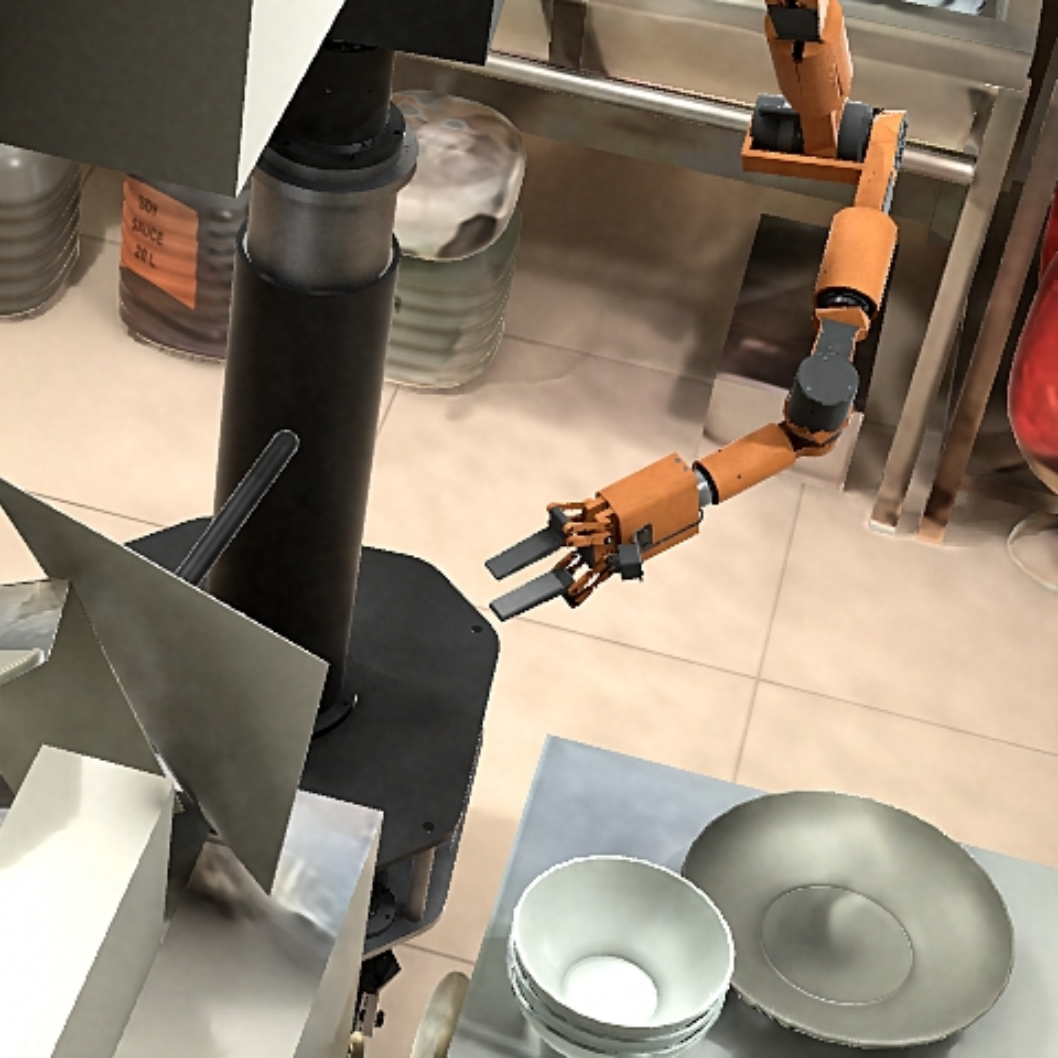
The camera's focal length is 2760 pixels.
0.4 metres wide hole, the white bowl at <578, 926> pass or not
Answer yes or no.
yes
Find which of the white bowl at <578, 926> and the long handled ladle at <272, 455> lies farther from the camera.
the long handled ladle
